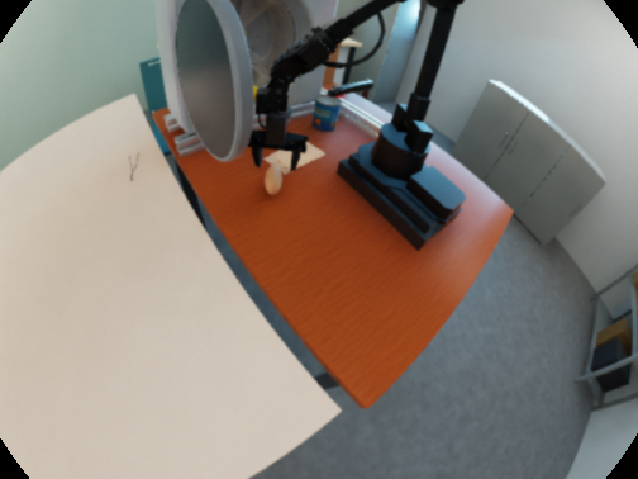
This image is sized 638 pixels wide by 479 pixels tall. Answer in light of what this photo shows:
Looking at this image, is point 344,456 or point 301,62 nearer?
point 301,62

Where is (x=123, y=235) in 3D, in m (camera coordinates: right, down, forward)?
(-0.363, -0.009, 0.382)

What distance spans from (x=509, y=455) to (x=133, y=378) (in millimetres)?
1639

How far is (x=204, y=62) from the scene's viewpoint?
25.8 cm

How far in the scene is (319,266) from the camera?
398 mm

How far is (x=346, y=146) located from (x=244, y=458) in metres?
0.646

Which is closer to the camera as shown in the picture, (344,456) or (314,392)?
(314,392)

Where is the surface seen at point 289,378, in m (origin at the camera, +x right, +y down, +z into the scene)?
(-0.039, 0.183, 0.306)

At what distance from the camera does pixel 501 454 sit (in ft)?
2.440

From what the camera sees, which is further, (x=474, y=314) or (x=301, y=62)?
(x=474, y=314)

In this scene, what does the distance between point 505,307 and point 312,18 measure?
1709mm

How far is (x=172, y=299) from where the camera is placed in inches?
13.31

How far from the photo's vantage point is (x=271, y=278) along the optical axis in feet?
1.229

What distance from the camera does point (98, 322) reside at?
0.286 m

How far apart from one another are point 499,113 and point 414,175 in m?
1.834

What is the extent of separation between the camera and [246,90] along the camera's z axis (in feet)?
0.765

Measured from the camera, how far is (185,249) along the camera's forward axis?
1.282ft

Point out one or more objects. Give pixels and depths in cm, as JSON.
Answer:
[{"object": "washing machine door", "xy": [213, 98], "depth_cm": 28.6}, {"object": "blue soup can", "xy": [320, 122], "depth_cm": 60.9}]
